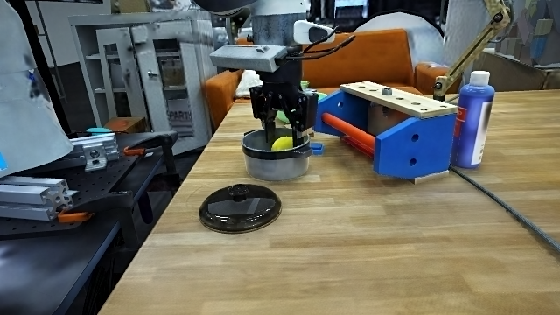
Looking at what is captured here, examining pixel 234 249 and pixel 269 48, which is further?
pixel 269 48

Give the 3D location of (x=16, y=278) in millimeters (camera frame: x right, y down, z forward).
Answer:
(-297, 137, 376)

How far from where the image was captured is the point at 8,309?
335mm

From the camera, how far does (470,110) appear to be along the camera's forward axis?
546mm

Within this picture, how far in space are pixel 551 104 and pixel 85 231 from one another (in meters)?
1.143

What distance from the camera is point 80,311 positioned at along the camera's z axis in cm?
130.7

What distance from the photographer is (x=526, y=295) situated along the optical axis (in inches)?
12.89

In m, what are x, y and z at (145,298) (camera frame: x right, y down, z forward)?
(-0.140, 0.147, 0.348)

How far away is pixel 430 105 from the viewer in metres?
0.529

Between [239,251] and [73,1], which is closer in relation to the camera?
[239,251]

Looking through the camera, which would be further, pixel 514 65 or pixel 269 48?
pixel 514 65

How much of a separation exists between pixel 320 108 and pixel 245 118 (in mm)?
309

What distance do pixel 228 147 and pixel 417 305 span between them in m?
0.515

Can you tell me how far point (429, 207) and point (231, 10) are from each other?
40.7 cm

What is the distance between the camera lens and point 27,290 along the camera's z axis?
35.7cm

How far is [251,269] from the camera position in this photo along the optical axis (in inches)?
14.96

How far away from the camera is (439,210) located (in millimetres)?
471
